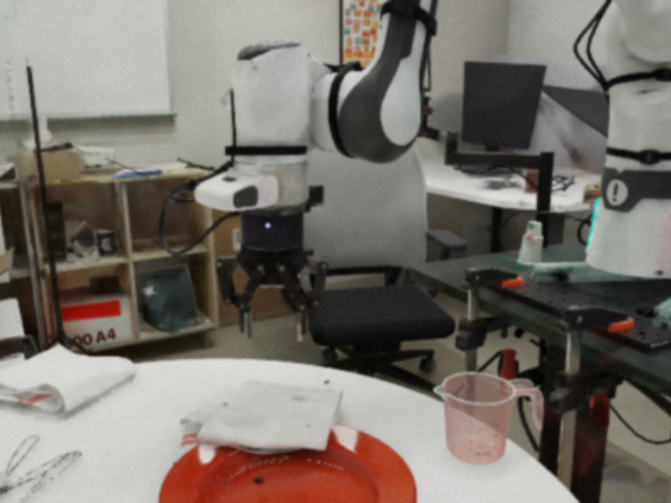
the translucent pink plastic cup @ [489, 417] distance to camera ... 29 inches
the white napkin @ [250, 415] depth ... 32 inches
the white napkin @ [250, 415] / the translucent pink plastic cup @ [489, 417] distance ... 11 inches
the thin black pole @ [56, 298] camera distance ... 98 inches
estimated 3D distance, the thin black pole @ [56, 298] to the surface at [63, 336] ... 6 inches
